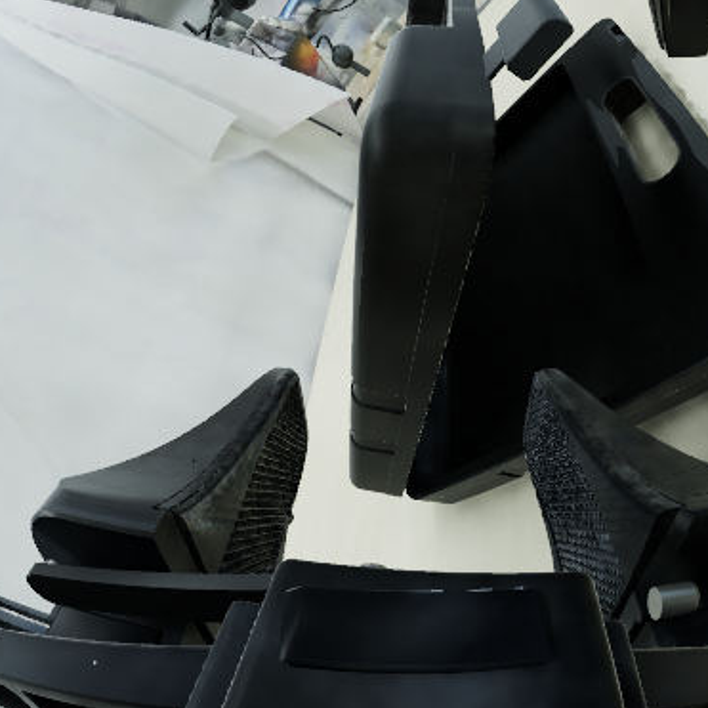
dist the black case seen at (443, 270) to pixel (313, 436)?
about 0.415 meters
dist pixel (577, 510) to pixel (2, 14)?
about 0.909 meters
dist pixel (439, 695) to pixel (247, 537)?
about 0.064 meters
